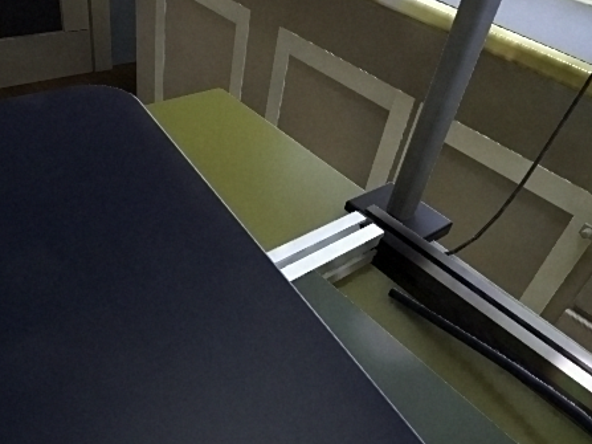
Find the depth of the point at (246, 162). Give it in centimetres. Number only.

63.6

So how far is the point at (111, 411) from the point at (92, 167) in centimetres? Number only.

16.3

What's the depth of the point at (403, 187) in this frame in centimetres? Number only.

56.7

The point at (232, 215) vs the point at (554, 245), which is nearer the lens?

point at (232, 215)

